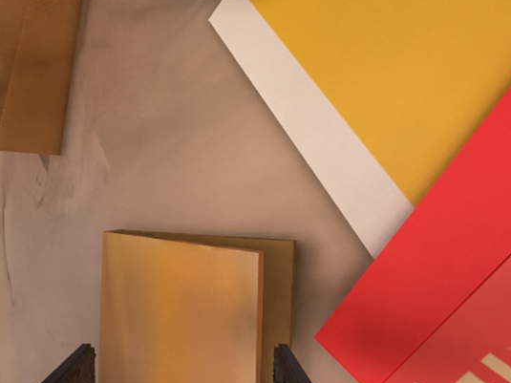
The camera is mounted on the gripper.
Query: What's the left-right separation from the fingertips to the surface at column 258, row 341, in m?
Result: Approximately 0.038 m right.
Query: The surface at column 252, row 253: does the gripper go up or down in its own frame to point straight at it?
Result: Shift up.
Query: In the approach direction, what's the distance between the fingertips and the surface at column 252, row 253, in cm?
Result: I'd say 4.3 cm.
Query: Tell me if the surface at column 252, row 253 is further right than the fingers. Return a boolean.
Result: True
